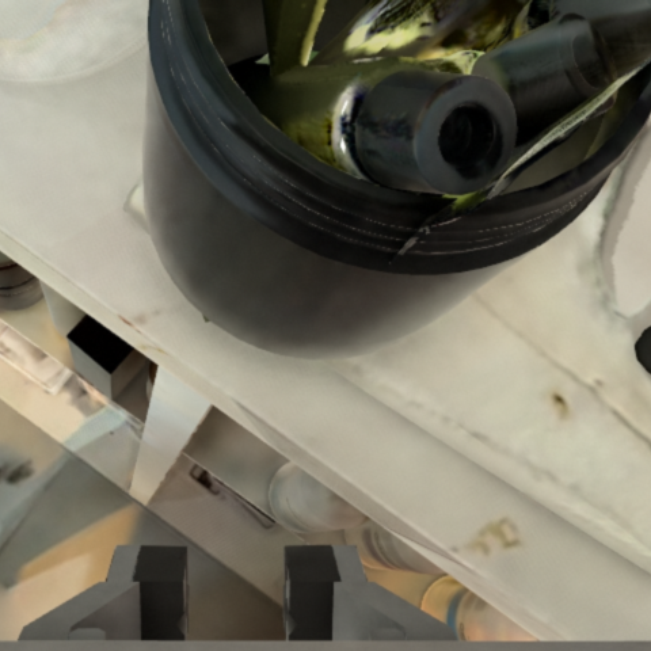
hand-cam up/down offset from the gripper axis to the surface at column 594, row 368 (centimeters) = up 1.3
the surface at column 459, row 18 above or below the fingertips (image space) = above
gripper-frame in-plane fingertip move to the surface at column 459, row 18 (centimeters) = right 4.9, up 11.4
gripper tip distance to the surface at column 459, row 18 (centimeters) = 12.9
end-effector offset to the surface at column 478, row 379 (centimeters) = right 8.1, up 1.1, forward 10.7
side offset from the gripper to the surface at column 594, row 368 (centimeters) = right 12.0
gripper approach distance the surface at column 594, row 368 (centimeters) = 11.1
